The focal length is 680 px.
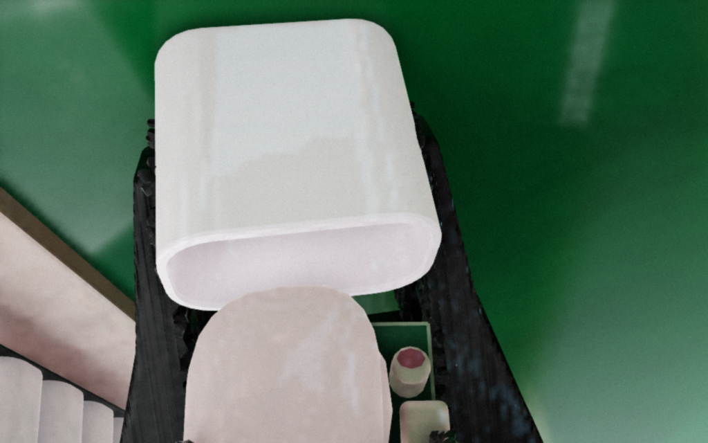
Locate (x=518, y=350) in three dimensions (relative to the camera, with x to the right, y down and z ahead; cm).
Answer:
(7.5, 5.9, 31.0)

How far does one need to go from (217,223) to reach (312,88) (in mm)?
29

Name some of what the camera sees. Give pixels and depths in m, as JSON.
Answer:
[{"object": "white plastic case", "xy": [236, 115], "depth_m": 0.108}]

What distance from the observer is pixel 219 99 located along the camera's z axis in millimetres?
110

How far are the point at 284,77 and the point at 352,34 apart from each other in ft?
0.05

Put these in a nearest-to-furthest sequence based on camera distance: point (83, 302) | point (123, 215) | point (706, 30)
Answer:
point (706, 30), point (123, 215), point (83, 302)

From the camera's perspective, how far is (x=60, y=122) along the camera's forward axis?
0.444 ft

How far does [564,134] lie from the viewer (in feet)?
0.54

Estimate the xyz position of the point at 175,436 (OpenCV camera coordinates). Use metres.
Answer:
(-0.032, 0.039, 0.123)

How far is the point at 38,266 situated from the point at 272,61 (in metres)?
0.09

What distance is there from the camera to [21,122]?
0.438ft

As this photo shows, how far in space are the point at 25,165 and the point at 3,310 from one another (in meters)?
0.06

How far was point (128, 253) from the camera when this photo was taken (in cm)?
18.3

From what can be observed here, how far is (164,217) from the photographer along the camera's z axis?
102 millimetres

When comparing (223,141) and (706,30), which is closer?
(223,141)

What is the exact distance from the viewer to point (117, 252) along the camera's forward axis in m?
0.18

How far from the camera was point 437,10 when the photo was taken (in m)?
0.12

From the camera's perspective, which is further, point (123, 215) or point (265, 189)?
point (123, 215)
